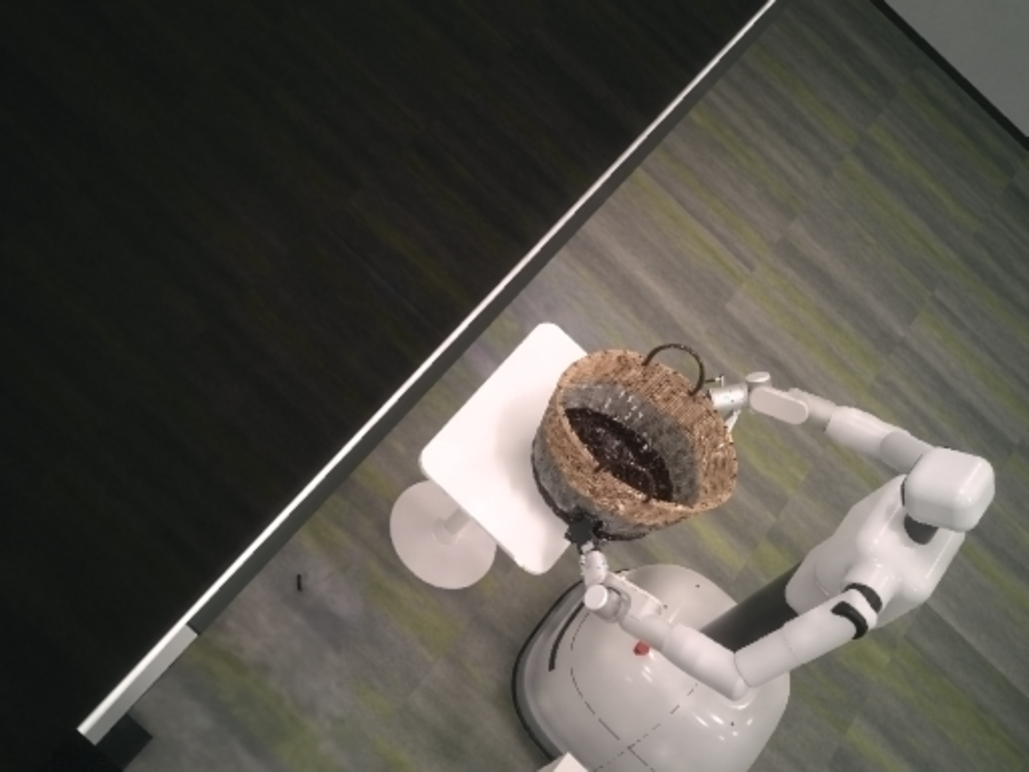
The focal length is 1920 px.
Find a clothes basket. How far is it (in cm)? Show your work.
Position in the image: (622, 489)
Edge pixels: (532, 478), (713, 408)
Apparent size = sqrt((713 - 532)^2 + (478 - 408)^2) = 194 px
Actual size: about 43.9 cm
Depth = focal length * actual size / apparent size = 1920 * 43.9 / 194 = 434.5 cm
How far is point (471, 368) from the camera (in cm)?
524.0
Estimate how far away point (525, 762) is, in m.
4.77
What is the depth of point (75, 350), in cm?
471.8
